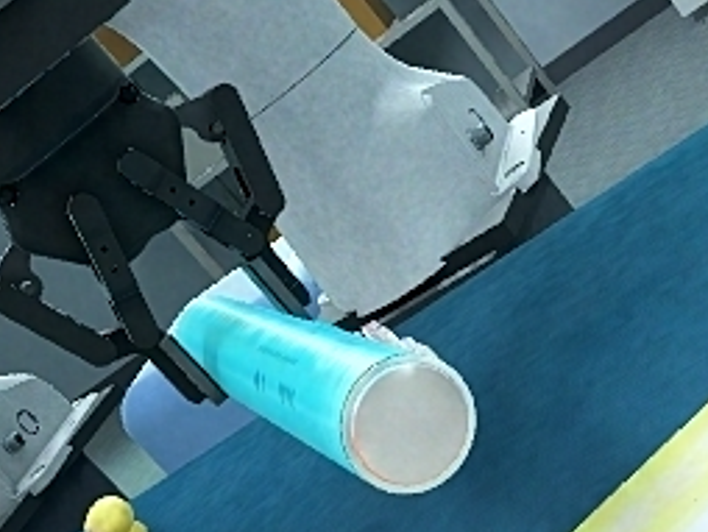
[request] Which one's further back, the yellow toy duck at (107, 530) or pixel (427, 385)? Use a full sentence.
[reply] When the yellow toy duck at (107, 530) and pixel (427, 385) are compared by camera distance, the farther is the yellow toy duck at (107, 530).
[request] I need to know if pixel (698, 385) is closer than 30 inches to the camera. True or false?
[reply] true
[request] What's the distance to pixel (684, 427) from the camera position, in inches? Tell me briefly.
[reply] The camera depth at pixel (684, 427) is 18.2 inches.
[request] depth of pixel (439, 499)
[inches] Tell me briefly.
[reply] The camera depth at pixel (439, 499) is 22.4 inches.
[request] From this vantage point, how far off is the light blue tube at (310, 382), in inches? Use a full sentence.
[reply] In camera coordinates, the light blue tube at (310, 382) has a depth of 17.1 inches.
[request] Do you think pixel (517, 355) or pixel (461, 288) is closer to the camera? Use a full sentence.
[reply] Of pixel (517, 355) and pixel (461, 288), the camera is closer to pixel (517, 355).
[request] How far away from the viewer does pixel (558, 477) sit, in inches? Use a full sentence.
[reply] As far as I can tell, pixel (558, 477) is 20.0 inches from the camera.
